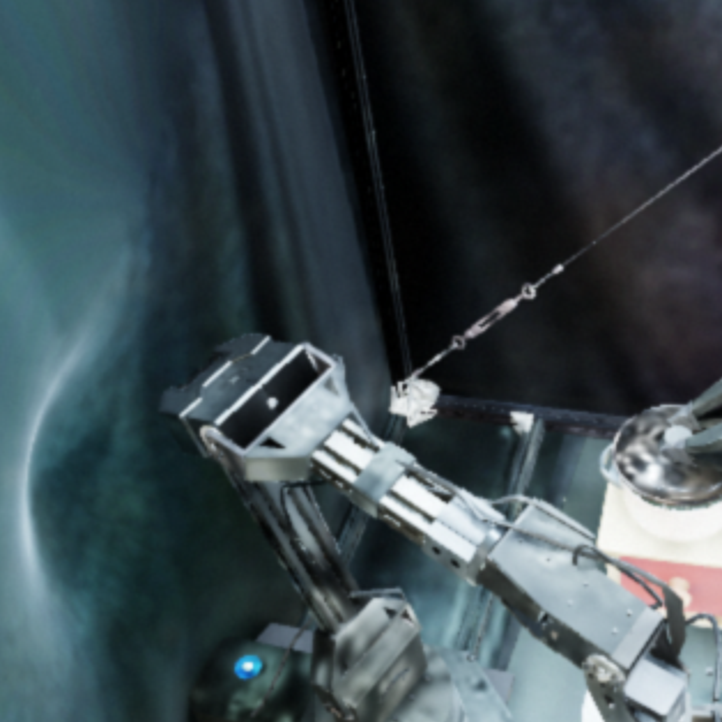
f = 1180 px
the spot at (318, 601) z distance from camera: 953 mm
camera range to the spot at (408, 164): 1187 mm
3D distance between the spot at (557, 359) and the spot at (408, 164): 289 mm
the spot at (697, 159) z-depth: 1068 mm
the spot at (557, 359) depth (from camera): 1310 mm
